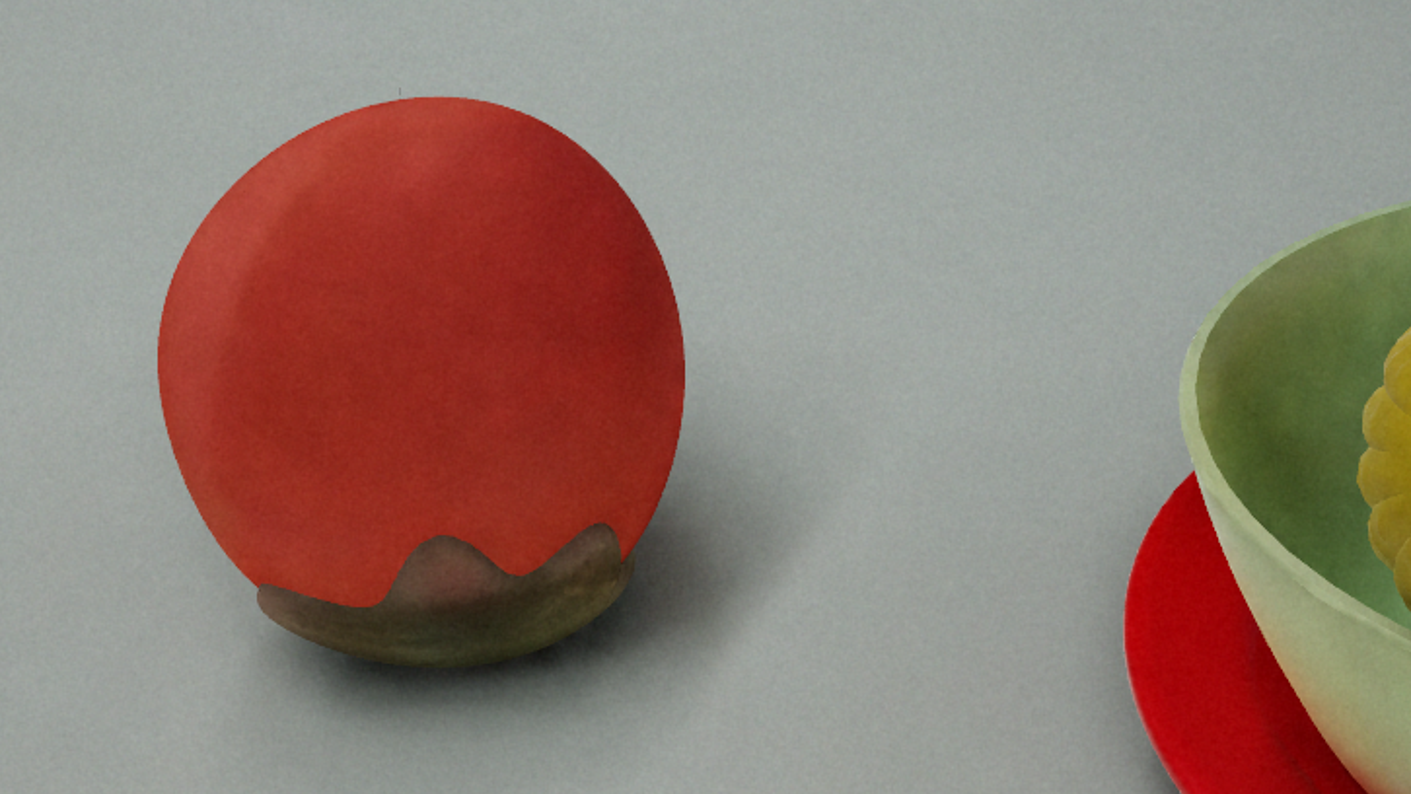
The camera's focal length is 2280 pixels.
Side to side, the width of the red fruit is about 2.0 inches.
